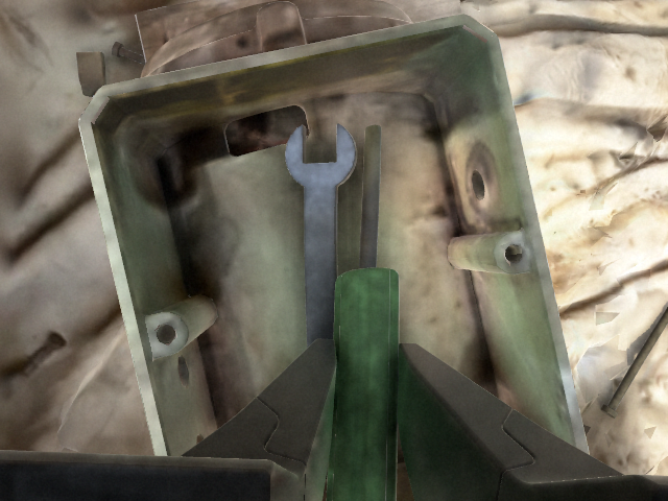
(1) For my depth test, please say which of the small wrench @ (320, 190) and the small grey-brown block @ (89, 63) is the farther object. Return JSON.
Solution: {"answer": "small grey-brown block"}
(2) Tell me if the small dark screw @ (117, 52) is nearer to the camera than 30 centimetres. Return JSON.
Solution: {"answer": true}
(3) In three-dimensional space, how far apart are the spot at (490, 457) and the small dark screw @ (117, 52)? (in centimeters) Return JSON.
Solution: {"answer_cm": 26.7}
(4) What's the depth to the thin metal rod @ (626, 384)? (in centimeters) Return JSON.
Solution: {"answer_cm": 27.0}
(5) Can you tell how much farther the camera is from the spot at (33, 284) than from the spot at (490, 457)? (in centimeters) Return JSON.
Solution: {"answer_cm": 18.7}
